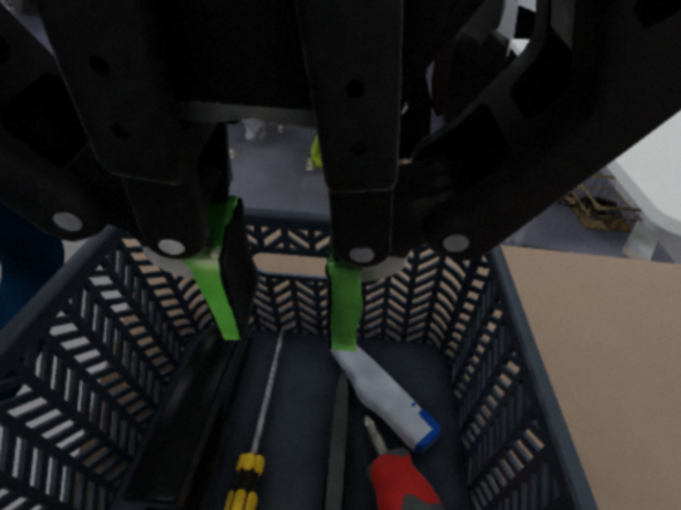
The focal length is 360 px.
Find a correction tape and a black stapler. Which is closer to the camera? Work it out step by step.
Correction tape: at (381, 401), depth ≈ 24.6 cm
Black stapler: at (188, 437), depth ≈ 19.3 cm
Depths: 19.3 < 24.6
Answer: black stapler
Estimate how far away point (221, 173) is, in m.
0.088
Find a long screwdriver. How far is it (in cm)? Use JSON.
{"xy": [250, 464], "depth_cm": 21.3}
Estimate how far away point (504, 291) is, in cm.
18.7
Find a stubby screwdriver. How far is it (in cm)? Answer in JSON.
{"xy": [400, 489], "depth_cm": 19.2}
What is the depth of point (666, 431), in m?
0.263
